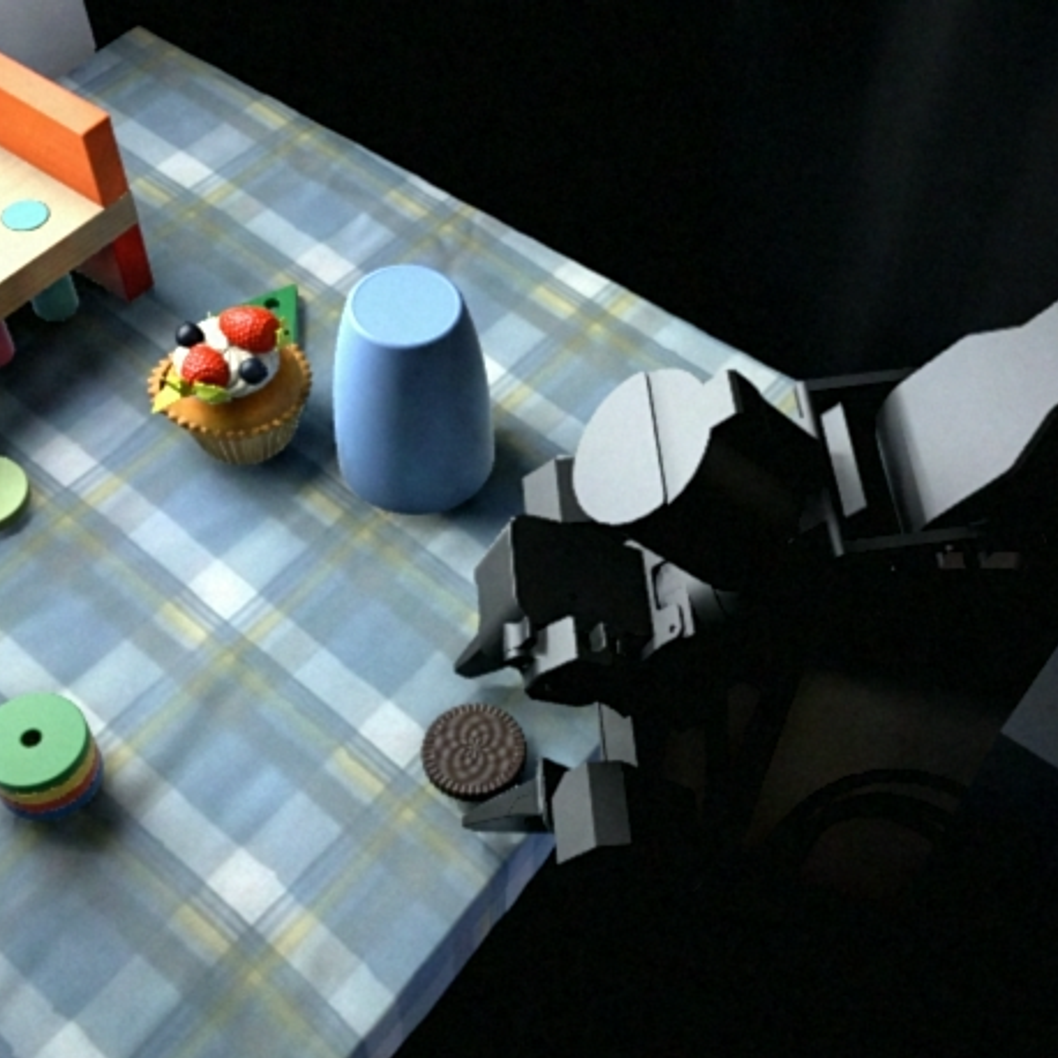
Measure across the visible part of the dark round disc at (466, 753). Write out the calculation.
True span ≈ 4.5 cm
Edges: (420, 753), (526, 753)
Span in pixels = 526 - 420 = 106 px
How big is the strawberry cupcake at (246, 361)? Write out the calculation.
True span ≈ 7.4 cm
Edges: (198, 444), (274, 314)
Span in pixels = √((274 - 198)² + (444 - 314)²) = 151 px
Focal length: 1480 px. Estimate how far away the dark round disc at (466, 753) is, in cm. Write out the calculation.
Depth = focal length · true span / span in pixels = 1480 · 4.5 / 106 = 62.8 cm
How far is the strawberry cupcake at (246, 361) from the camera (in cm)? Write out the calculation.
Depth = focal length · true span / span in pixels = 1480 · 7.4 / 151 = 72.5 cm
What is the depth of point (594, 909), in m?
1.397
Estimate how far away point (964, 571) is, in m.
0.489
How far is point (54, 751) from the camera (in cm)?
59.6
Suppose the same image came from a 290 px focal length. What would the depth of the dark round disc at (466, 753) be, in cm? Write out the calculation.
Depth = focal length · true span / span in pixels = 290 · 4.5 / 106 = 12.3 cm
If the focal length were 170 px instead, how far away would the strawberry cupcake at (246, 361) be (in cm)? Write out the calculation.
Depth = focal length · true span / span in pixels = 170 · 7.4 / 151 = 8.3 cm
